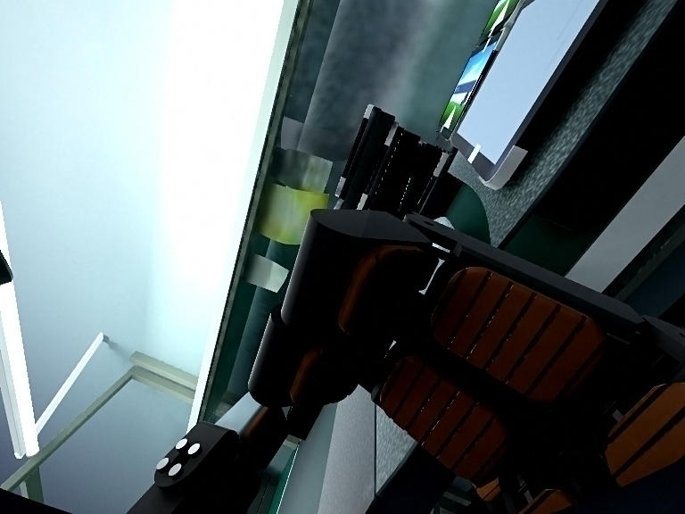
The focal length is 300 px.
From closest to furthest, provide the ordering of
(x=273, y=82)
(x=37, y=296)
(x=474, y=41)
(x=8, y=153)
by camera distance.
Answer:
(x=273, y=82), (x=474, y=41), (x=8, y=153), (x=37, y=296)

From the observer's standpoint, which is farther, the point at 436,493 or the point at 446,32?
the point at 446,32

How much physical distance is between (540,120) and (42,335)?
195.6cm

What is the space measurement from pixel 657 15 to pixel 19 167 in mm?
1547

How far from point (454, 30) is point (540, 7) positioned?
50.0 cm

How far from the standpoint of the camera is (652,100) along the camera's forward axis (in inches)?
6.53

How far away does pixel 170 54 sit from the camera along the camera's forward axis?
0.80 metres

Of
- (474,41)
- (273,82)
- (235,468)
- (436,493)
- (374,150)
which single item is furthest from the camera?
(474,41)

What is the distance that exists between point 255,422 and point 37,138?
1.36 metres

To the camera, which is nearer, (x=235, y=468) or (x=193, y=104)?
(x=235, y=468)

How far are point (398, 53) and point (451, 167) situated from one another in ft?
1.48

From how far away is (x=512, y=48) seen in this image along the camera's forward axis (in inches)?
11.93

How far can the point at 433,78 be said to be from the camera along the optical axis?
2.348ft

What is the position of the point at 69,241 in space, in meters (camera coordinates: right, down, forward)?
(-1.021, -0.058, 1.113)

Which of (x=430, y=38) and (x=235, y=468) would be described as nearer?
(x=235, y=468)

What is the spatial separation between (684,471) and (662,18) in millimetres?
221

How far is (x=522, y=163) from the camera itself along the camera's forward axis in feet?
0.69

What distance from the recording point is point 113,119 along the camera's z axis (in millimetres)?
895

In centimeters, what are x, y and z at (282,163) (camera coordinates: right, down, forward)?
(-13.2, -20.5, 65.6)

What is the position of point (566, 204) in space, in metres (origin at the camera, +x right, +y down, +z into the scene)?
(0.145, -0.034, 0.193)

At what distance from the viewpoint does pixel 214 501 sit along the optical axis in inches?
3.83

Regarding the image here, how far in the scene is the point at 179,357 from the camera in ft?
4.13

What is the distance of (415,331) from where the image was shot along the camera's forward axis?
2.79 inches
